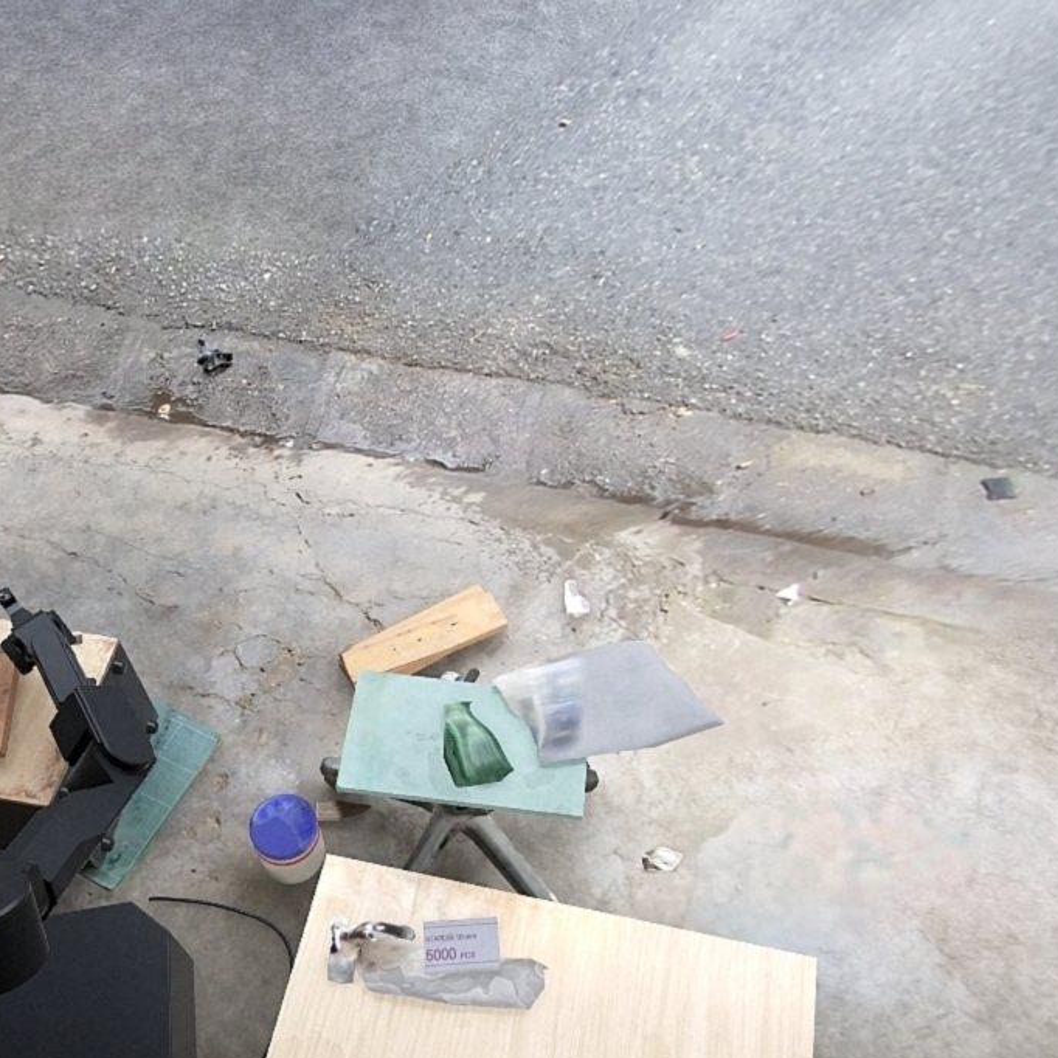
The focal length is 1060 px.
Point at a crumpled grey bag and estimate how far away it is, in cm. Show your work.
Position in the image: (376, 962)
Endpoints: (356, 961), (544, 989)
Apparent size = √((544 - 356)² + (989 - 961)²) = 190 px
Real size ≈ 32.5 cm
Distance from the camera = focal length × real size / apparent size = 1060 × 32.5 / 190 = 181.3 cm
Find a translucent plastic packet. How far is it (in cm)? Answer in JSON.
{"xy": [563, 694], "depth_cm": 188.6}
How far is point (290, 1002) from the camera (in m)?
1.804
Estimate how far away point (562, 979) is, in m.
1.846
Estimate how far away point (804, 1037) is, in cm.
181.6
